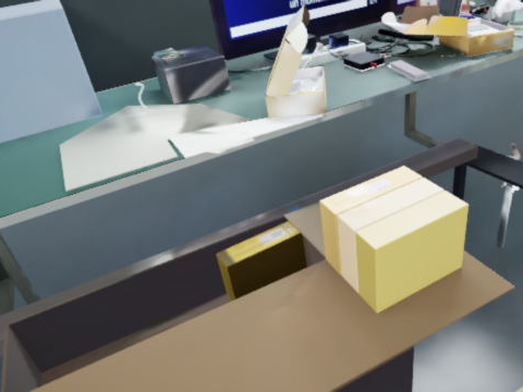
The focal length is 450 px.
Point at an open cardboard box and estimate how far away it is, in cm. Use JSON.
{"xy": [463, 43], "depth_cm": 150.7}
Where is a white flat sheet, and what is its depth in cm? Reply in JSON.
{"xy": [133, 129], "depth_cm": 129.9}
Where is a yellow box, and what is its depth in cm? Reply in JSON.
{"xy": [416, 246], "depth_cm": 85.0}
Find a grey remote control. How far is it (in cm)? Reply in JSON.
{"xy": [418, 74], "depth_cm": 136.3}
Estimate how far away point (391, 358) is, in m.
0.799
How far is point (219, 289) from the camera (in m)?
1.213
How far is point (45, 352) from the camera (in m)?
1.053
